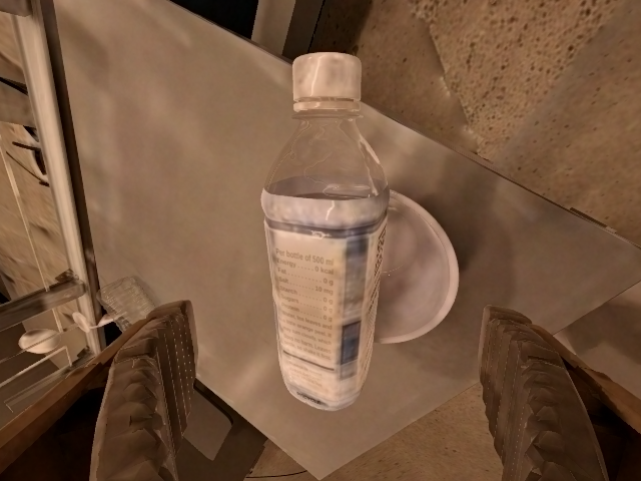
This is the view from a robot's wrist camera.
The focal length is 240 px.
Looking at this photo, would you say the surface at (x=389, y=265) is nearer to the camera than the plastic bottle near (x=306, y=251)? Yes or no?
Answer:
No.
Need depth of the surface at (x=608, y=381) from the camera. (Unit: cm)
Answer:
5.2cm.
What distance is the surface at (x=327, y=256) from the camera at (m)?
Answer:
0.109m.
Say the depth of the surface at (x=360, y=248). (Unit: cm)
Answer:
10.9cm.
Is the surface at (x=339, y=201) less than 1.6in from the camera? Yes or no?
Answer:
No.
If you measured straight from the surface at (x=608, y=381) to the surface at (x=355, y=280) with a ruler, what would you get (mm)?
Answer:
80mm.
